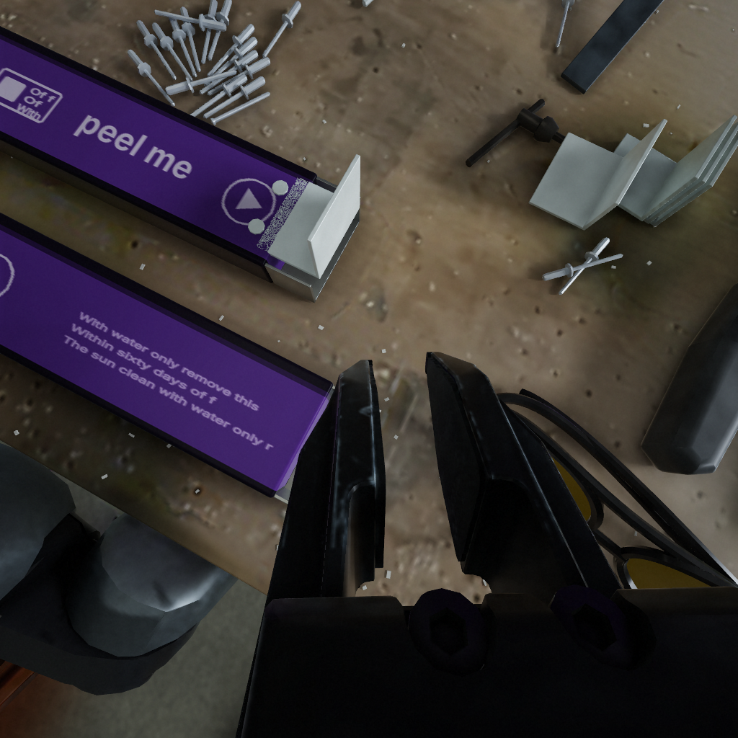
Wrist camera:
What about the angle bracket @ x=575, y=194, within 12 inches of the jaw tips? Return a boolean.

true

Report the distance the long purple beam @ x=139, y=172 lies ahead of the fingertips along the gripper's heading. Give it in inches. Say it as you would aloud.

five inches

Should the jaws be shifted right to match up with the long purple beam @ x=139, y=172? Return a boolean.

false

Give the horizontal offset in the image from the fingertips to point x=589, y=178. Give it in inches. Say it as you would aloud.

five inches right

left or right for point x=596, y=173

right

